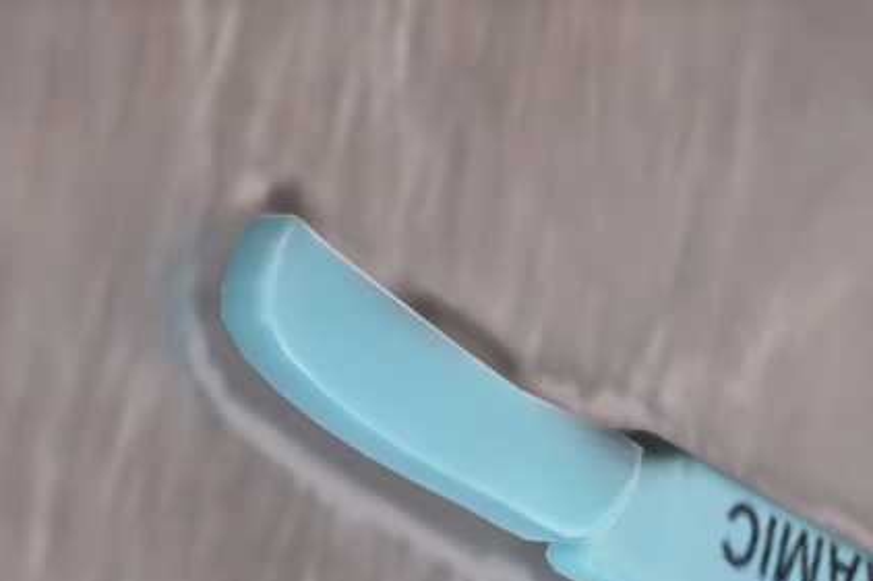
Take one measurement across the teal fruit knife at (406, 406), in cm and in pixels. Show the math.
True size: about 1.6 cm
Edge pixels: (372, 458), (450, 340)
Apparent size = sqrt((450 - 372)^2 + (458 - 340)^2) = 141 px
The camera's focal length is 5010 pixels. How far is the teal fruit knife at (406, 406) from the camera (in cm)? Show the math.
Distance from the camera = focal length * true size / apparent size = 5010 * 1.6 / 141 = 56.9 cm
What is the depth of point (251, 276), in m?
0.552
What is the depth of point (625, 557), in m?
0.600
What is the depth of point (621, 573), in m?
0.600
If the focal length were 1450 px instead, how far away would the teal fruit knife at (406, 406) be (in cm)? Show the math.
Distance from the camera = focal length * true size / apparent size = 1450 * 1.6 / 141 = 16.5 cm
